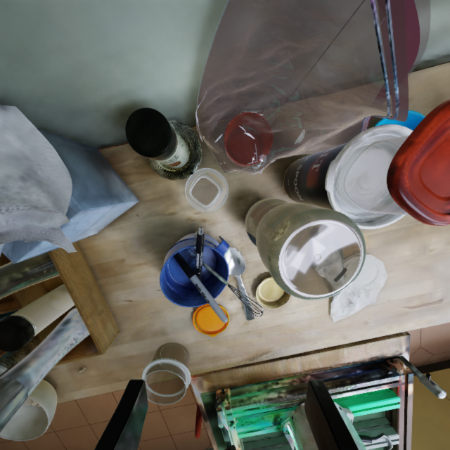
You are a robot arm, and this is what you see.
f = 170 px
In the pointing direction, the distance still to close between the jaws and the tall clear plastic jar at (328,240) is 0.050m.
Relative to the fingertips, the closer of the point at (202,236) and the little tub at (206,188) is the point at (202,236).
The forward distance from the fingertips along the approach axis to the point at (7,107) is 0.079m.
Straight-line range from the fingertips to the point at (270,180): 0.280m.
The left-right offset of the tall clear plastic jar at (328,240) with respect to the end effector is 0.084m right.
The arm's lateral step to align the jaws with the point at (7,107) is 0.184m left.
